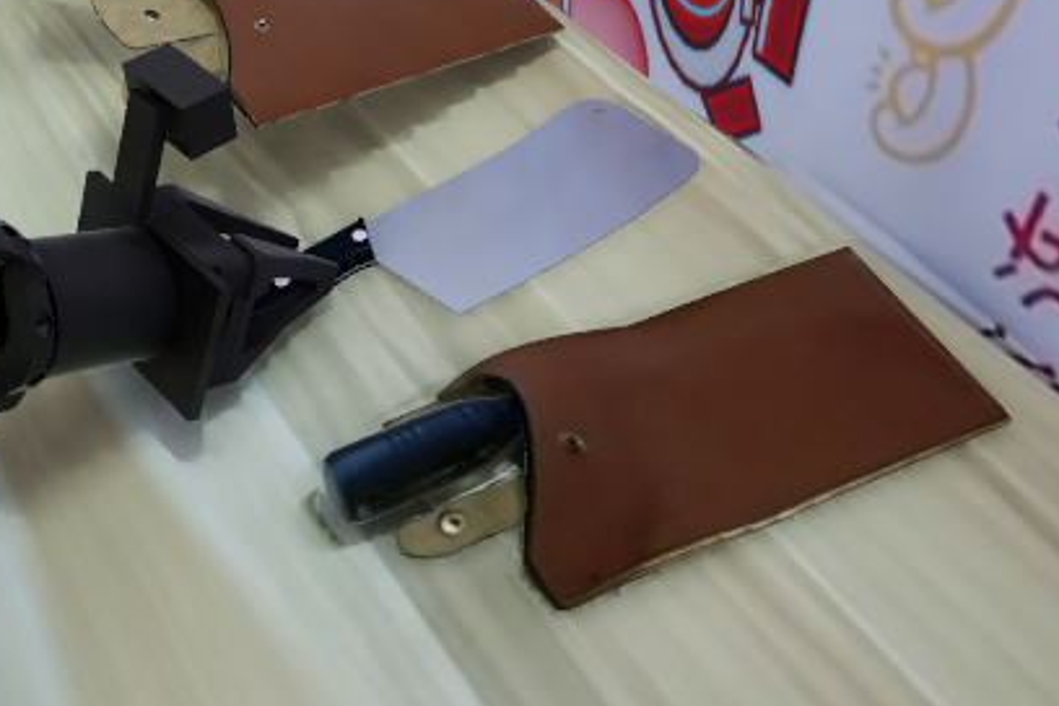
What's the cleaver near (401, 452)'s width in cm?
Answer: 3.2 cm.
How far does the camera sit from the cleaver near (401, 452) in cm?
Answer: 48.2 cm.
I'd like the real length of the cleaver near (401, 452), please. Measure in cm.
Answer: 8.6 cm.
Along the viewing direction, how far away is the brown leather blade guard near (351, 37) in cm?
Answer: 63.1 cm.
